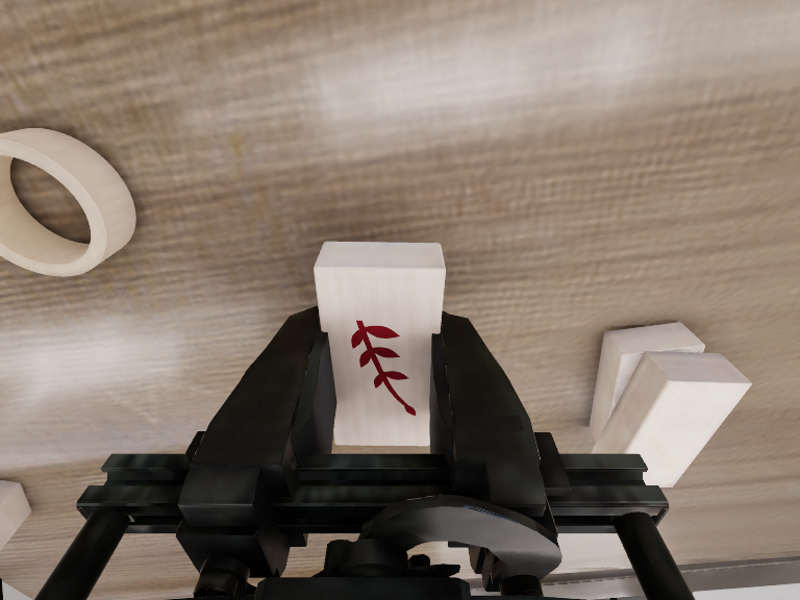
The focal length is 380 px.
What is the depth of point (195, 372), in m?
0.165
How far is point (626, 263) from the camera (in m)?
0.136
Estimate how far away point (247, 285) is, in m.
0.141
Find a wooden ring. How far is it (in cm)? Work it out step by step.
Pixel: (30, 253)
Opposite edges: (68, 135), (68, 276)
Apparent size = 276 − 135 = 141 px
Physical size ≈ 4.2 cm
Depth = focal length × physical size / apparent size = 380 × 4.2 / 141 = 11.3 cm
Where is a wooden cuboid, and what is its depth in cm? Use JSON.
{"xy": [397, 317], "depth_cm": 8.9}
